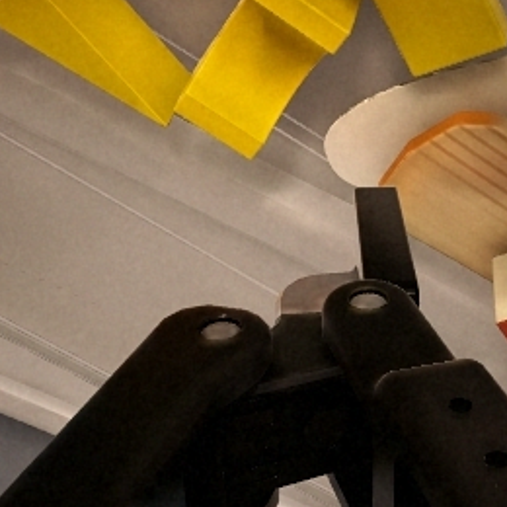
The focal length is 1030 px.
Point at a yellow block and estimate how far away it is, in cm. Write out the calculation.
Location: (258, 32)
Edge pixels: (227, 19), (308, 73)
Apparent size = √((308 - 227)² + (73 - 19)²) = 97 px
Physical size ≈ 2.9 cm
Depth = focal length · physical size / apparent size = 1030 · 2.9 / 97 = 30.8 cm
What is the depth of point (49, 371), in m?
0.456
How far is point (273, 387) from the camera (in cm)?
12.2
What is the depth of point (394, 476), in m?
0.107
